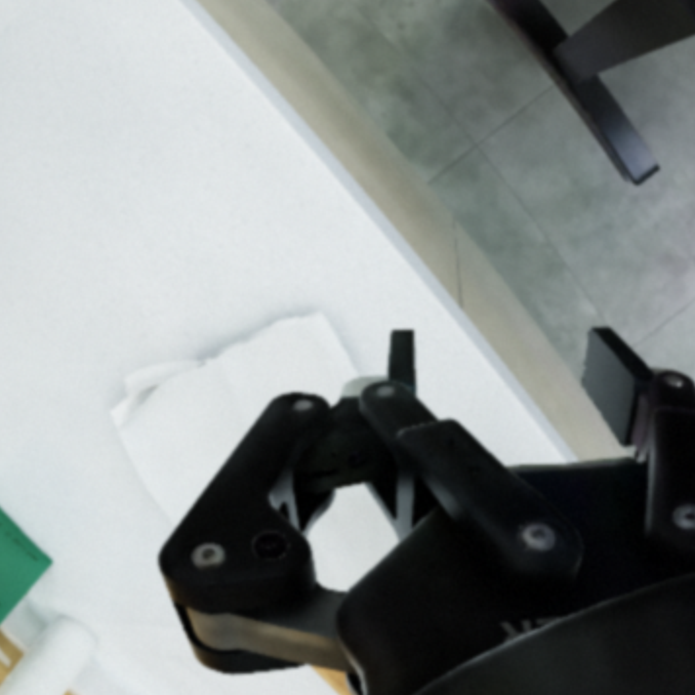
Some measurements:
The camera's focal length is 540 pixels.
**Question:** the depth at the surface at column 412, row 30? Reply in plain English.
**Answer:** I'd estimate 38.6 inches.

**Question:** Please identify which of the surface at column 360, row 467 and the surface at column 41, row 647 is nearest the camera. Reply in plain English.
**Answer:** The surface at column 360, row 467, I think.

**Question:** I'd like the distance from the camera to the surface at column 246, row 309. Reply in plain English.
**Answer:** 13.2 inches or so.

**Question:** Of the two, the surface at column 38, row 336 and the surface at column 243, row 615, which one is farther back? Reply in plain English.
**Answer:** The surface at column 38, row 336, by depth.

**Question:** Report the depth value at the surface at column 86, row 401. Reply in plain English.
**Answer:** It's about 15.3 inches away.

